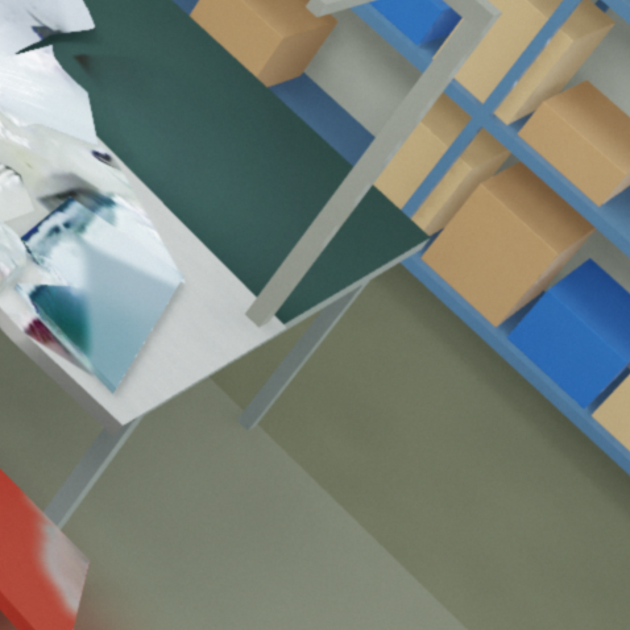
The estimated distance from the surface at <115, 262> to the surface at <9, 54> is 0.62 metres.
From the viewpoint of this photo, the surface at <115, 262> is 3.26 metres away.
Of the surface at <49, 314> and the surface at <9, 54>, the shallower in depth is the surface at <49, 314>.
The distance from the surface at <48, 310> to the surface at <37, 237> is 0.20 metres.
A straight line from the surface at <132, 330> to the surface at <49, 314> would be 0.17 metres long.
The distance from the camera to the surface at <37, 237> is 3.18 metres.
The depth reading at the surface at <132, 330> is 3.14 metres.
